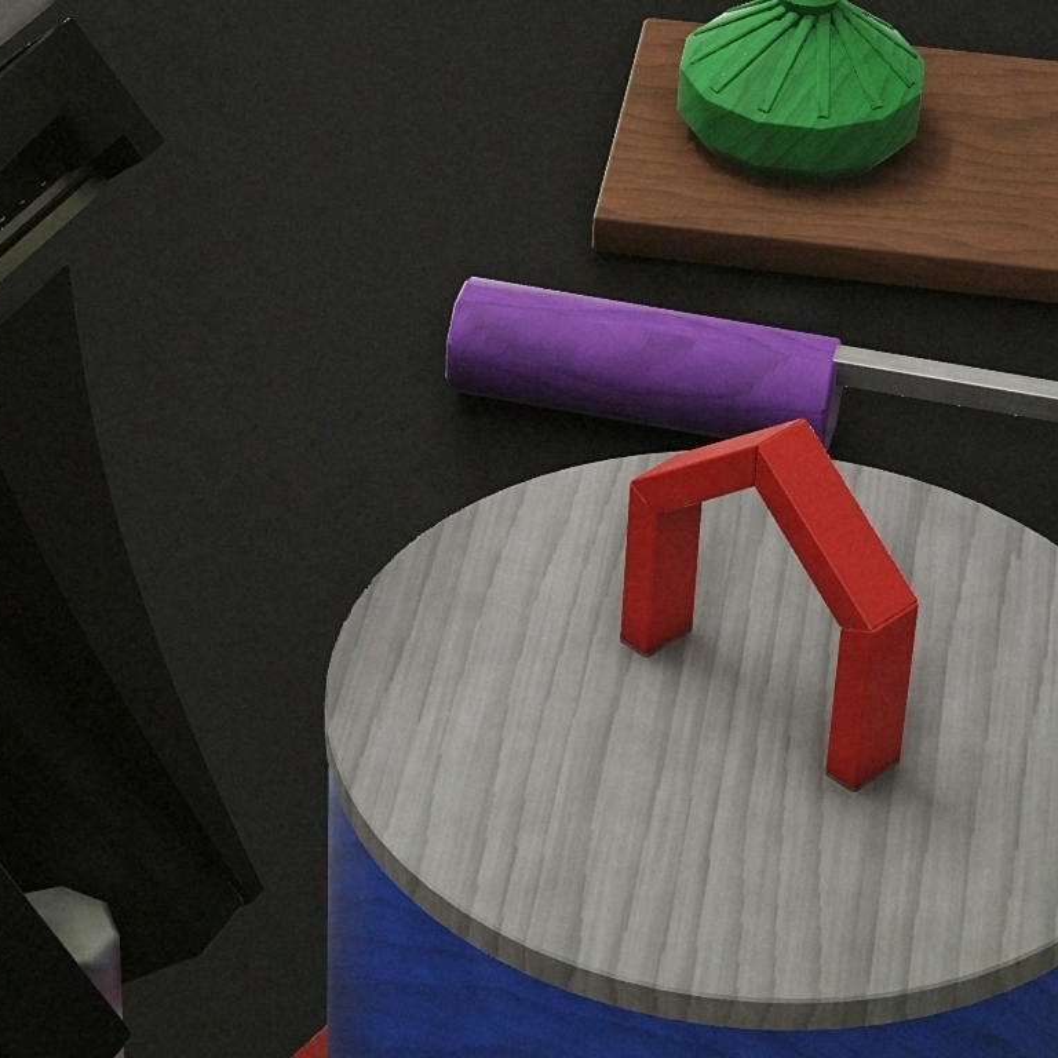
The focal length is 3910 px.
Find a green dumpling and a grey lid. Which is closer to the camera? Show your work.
Green dumpling: pixel (809, 70), depth ≈ 70.0 cm
Grey lid: pixel (863, 708), depth ≈ 37.3 cm
Comparison: 37.3 < 70.0
Closer to the camera: grey lid
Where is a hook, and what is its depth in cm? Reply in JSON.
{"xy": [573, 346], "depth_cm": 65.0}
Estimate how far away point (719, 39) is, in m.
0.711
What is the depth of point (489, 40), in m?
0.762
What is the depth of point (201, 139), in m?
0.728
